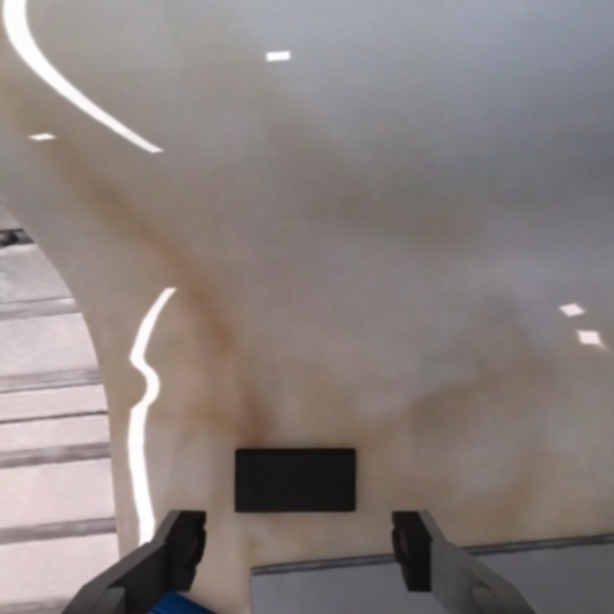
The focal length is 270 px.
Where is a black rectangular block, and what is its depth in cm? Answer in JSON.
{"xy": [306, 469], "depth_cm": 14.3}
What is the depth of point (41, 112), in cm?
8.5
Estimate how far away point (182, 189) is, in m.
0.104
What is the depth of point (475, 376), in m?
0.150
